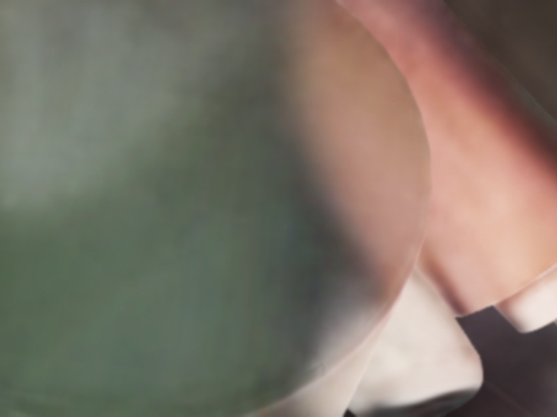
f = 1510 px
Where along the depth axis is point (267, 257), counting from the camera? Measure in inches.
20.1

Quick check: how far is point (250, 257) from point (3, 243)? Measure in inches.
3.3

Point (3, 243) — depth? Measure in inches.
19.9

What's the z-distance of point (180, 406) from the camera? Measure in inches.
18.7

distance camera point (35, 381)
Measure in inches.
18.7

How long would a straight line from point (202, 175) to point (121, 178) be? Measure in inches.
1.1

What distance is there between point (180, 406) and point (35, 381)? Measure in inches.
1.8

